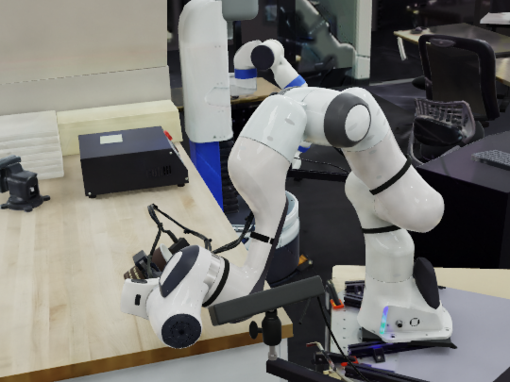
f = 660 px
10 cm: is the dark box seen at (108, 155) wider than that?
yes
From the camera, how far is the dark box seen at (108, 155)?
Depth: 216 cm.
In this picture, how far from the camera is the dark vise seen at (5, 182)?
The camera is 219 cm from the dark vise seen at (5, 182).
